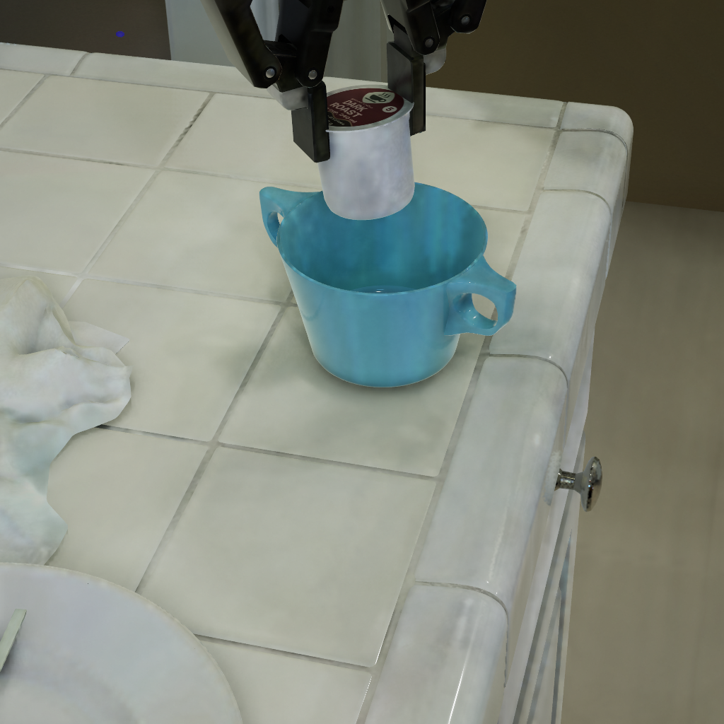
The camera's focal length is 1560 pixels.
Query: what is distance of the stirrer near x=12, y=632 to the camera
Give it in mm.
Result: 587 millimetres
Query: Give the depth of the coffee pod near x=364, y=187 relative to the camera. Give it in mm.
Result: 674 millimetres
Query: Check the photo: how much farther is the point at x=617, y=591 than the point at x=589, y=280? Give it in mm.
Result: 1090 millimetres
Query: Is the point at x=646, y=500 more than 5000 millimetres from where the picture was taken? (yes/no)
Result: No
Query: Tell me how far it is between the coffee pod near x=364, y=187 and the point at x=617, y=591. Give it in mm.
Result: 1311 millimetres
